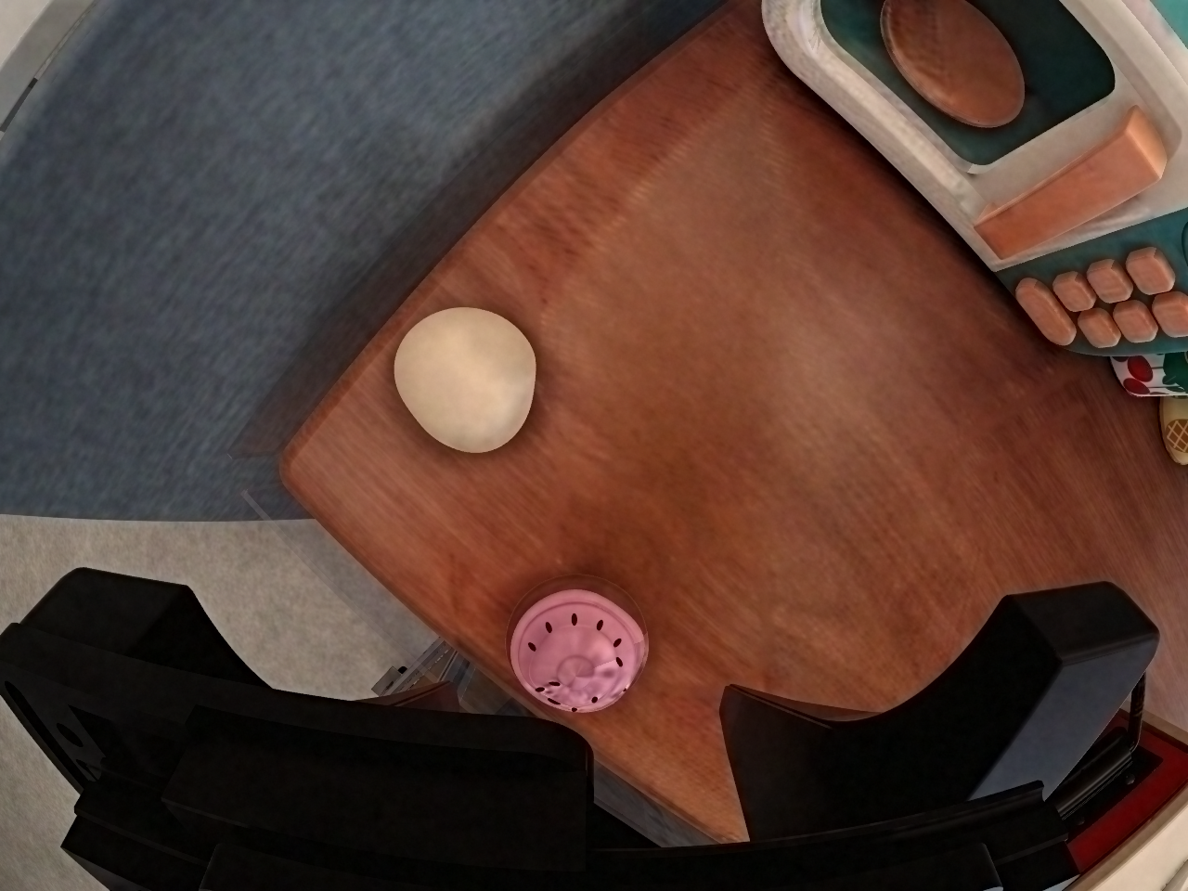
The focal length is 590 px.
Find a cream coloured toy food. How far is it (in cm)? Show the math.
Position in the image: (476, 354)
Opposite edges: (416, 324), (520, 428)
Size in the image = √((520 − 416)² + (428 − 324)²) = 147 px
Actual size ≈ 5.1 cm
Distance = focal length × actual size ÷ size in the image = 590 × 5.1 ÷ 147 = 20.5 cm
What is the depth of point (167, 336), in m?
0.170
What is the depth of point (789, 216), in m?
0.225
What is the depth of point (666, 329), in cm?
22.6
